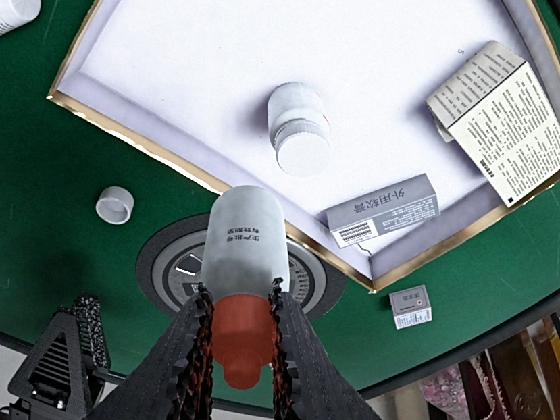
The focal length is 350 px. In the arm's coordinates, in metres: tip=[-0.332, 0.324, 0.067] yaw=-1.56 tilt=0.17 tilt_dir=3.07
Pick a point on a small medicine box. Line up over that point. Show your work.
Small medicine box: pixel (410, 300)
Where the gripper would land: (248, 186)
Offset right in the image: about 0.178 m
Offset up in the image: about -0.244 m
Image right, in the arm's axes = (cos(yaw), sin(yaw)) = (cos(-1.56), sin(-1.56)) = (0.011, -1.000)
Image up, in the arm's axes = (-sin(yaw), cos(yaw)) = (1.000, 0.011)
Move = offset right * image right + offset up * image up = 0.178 * (0.011, -1.000) + (-0.244) * (1.000, 0.011) = (-0.242, -0.181) m
New position = tip + move = (-0.332, 0.324) + (-0.242, -0.181) = (-0.574, 0.143) m
Distance to move = sqrt((-0.242)^2 + (-0.181)^2) = 0.302 m
Lined up already (within 0.02 m)? 0.302 >= 0.02, so no
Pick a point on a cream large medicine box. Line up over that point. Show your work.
Cream large medicine box: pixel (511, 120)
Where the gripper would land: (248, 186)
Offset right in the image: about 0.161 m
Offset up in the image: about 0.003 m
Image right, in the arm's axes = (cos(yaw), sin(yaw)) = (cos(-1.56), sin(-1.56)) = (0.011, -1.000)
Image up, in the arm's axes = (-sin(yaw), cos(yaw)) = (1.000, 0.011)
Move = offset right * image right + offset up * image up = 0.161 * (0.011, -1.000) + 0.003 * (1.000, 0.011) = (0.005, -0.161) m
New position = tip + move = (-0.332, 0.324) + (0.005, -0.161) = (-0.327, 0.163) m
Distance to move = sqrt(0.005^2 + (-0.161)^2) = 0.161 m
Lined up already (within 0.02 m)? 0.161 >= 0.02, so no
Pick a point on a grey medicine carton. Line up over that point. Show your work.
Grey medicine carton: pixel (368, 219)
Where the gripper would land: (248, 186)
Offset right in the image: about 0.088 m
Offset up in the image: about -0.105 m
Image right, in the arm's axes = (cos(yaw), sin(yaw)) = (cos(-1.56), sin(-1.56)) = (0.011, -1.000)
Image up, in the arm's axes = (-sin(yaw), cos(yaw)) = (1.000, 0.011)
Move = offset right * image right + offset up * image up = 0.088 * (0.011, -1.000) + (-0.105) * (1.000, 0.011) = (-0.104, -0.089) m
New position = tip + move = (-0.332, 0.324) + (-0.104, -0.089) = (-0.436, 0.235) m
Distance to move = sqrt((-0.104)^2 + (-0.089)^2) = 0.137 m
Lined up already (within 0.02 m)? 0.137 >= 0.02, so no
